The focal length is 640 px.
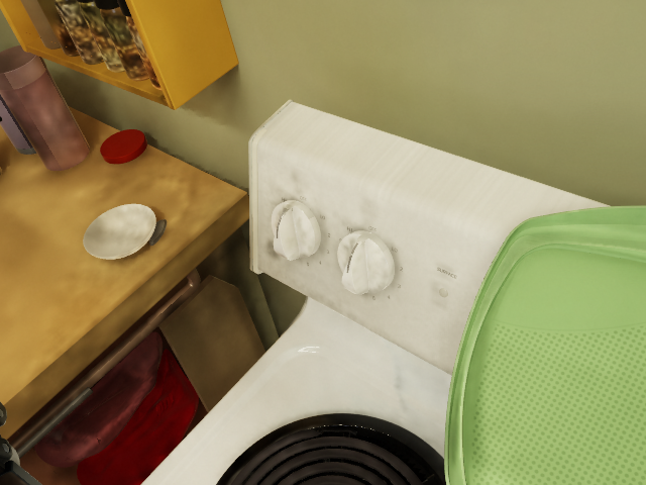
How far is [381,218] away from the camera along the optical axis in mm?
481

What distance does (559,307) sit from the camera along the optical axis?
37.7cm

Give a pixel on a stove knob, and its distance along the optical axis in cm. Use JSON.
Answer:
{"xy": [294, 238], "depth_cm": 53.4}

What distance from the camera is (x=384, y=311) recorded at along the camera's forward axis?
515 millimetres

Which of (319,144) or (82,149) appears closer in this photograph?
(319,144)

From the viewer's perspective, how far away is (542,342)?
0.371 meters

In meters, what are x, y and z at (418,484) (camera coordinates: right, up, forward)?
(0.082, -0.207, 0.546)

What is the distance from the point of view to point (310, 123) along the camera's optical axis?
0.539 metres

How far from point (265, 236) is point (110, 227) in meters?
0.375

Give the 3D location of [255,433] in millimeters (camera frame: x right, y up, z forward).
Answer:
(-66, -187, 620)

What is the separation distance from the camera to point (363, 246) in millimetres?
487

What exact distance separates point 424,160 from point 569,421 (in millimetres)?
215

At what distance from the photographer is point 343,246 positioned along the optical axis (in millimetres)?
504

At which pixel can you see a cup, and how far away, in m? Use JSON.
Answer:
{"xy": [47, 113], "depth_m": 0.931}

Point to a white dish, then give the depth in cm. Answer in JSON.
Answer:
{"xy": [122, 225], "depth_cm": 87.0}

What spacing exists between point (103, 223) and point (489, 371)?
2.123ft

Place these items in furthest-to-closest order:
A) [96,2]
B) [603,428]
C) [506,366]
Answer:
[96,2] > [506,366] > [603,428]

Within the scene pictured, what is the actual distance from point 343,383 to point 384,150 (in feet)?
0.855

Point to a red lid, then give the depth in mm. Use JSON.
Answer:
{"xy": [134, 141], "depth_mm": 993}

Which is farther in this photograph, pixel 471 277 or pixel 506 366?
pixel 471 277

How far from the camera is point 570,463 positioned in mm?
333
